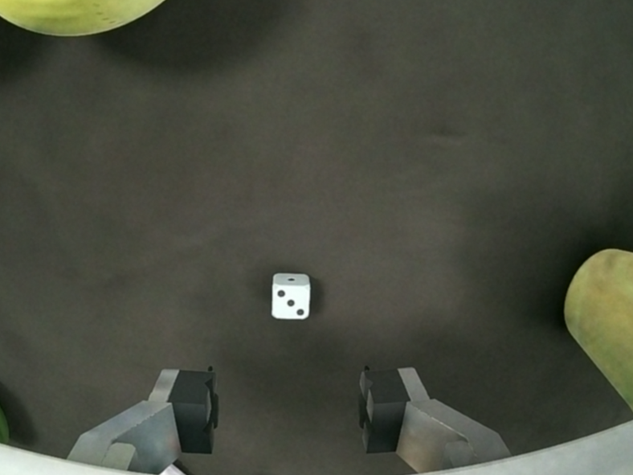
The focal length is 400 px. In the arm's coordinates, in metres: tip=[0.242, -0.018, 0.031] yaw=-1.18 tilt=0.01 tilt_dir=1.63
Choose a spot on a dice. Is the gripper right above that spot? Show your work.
Dice: pixel (292, 299)
Where the gripper would land: (287, 302)
Gap right in the image ≈ 0.002 m
Gap up in the image ≈ 0.002 m
Image right, in the arm's axes = (cos(yaw), sin(yaw)) = (cos(-1.18), sin(-1.18)) = (0.381, -0.925)
Image up, in the arm's axes = (-sin(yaw), cos(yaw)) = (0.925, 0.381)
Move = gap right × image right + gap up × image up = 0.002 × (0.381, -0.925) + 0.002 × (0.925, 0.381) = (0.003, -0.001) m
Target = tip + move = (0.242, -0.018) + (0.003, -0.001) = (0.245, -0.019) m
Length of the move = √(0.003² + (-0.001)²) = 0.003 m
Lined up (within 0.02 m)? 0.003 < 0.02, so yes
